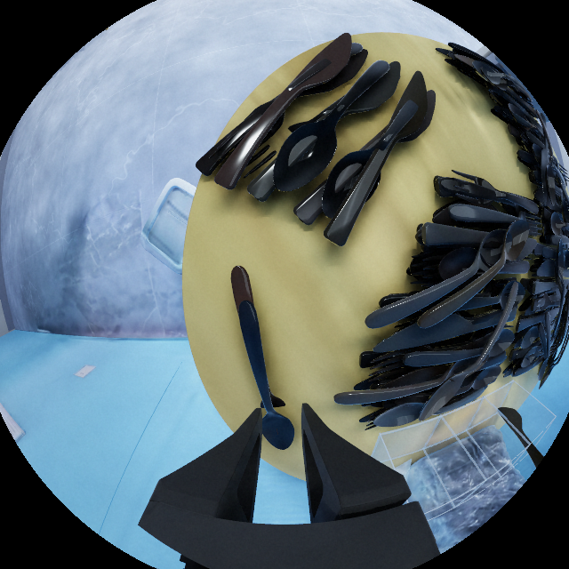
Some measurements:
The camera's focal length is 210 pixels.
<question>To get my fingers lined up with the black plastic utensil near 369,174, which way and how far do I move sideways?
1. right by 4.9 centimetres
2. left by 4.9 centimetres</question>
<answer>1</answer>
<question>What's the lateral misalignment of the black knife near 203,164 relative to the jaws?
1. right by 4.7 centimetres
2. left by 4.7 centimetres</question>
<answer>2</answer>
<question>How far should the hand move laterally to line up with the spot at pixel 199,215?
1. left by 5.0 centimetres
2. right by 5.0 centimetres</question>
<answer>1</answer>
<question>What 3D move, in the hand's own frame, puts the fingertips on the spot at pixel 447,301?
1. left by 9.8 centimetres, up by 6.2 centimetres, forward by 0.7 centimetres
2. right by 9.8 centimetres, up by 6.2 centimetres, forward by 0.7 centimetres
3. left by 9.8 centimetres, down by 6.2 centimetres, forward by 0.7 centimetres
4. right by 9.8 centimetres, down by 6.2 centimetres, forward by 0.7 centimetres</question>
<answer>2</answer>
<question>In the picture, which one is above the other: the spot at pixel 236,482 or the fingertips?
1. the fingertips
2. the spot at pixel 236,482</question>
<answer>1</answer>
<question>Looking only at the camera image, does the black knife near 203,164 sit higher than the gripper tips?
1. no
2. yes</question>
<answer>2</answer>
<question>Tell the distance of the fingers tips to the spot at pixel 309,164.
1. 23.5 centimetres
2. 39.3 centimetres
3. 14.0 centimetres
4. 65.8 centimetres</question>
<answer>3</answer>
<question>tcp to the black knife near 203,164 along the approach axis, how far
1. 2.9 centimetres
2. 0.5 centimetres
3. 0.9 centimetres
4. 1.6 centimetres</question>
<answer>1</answer>
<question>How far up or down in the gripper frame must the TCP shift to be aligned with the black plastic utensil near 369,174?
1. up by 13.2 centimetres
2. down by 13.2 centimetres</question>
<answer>1</answer>
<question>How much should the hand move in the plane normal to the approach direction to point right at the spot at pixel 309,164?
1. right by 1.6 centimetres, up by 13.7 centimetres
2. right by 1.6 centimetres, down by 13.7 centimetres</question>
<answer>1</answer>
